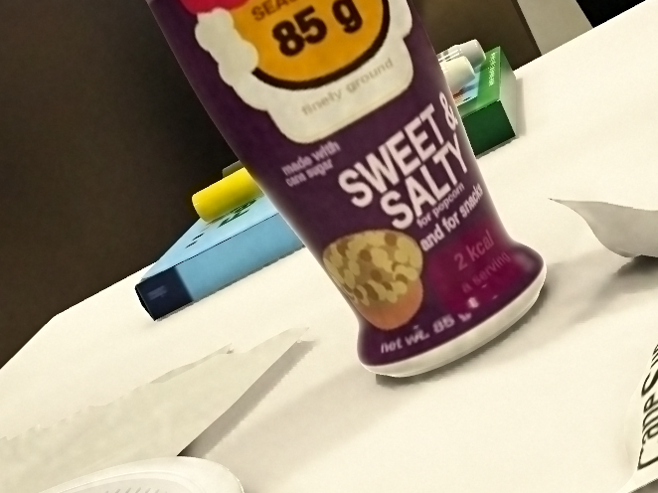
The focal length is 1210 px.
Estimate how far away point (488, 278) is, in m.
0.26
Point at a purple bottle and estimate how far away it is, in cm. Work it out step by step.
Position in the image: (360, 203)
Opposite edges: (260, 189), (450, 90)
Size in the image = sqrt((450 - 260)**2 + (189 - 90)**2) = 214 px
Actual size ~ 4.5 cm
Distance = focal length * actual size / size in the image = 1210 * 4.5 / 214 = 25.4 cm
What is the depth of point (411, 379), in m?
0.27
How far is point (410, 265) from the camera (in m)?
0.26
